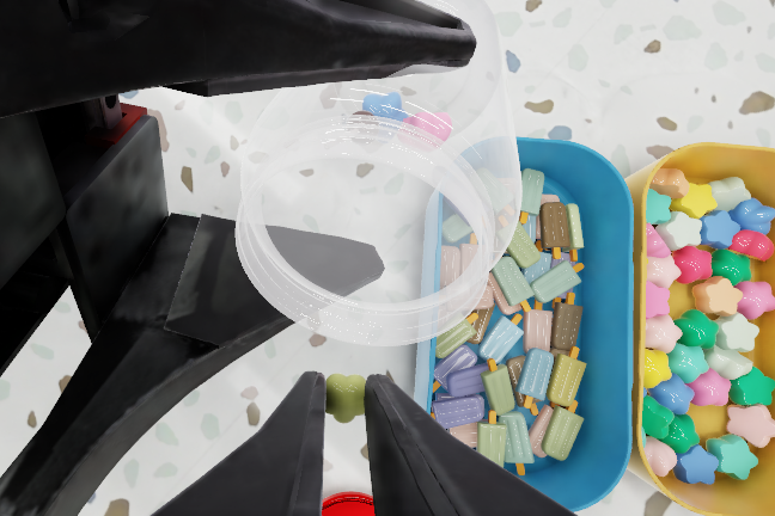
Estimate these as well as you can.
<question>What is the projected distance from the fingertips to the clear jar along the approach direction?</question>
<answer>about 15 millimetres</answer>
<question>how far r the fingers from the star candy at (685, 437)</question>
<answer>about 251 millimetres</answer>
<question>Which direction and how far sideways to align the fingertips with the clear jar?</question>
<answer>13 millimetres to the right</answer>
<question>Quick one: lateral offset from the jaws to the ice lolly at (535, 379)?</question>
<answer>115 millimetres to the right</answer>
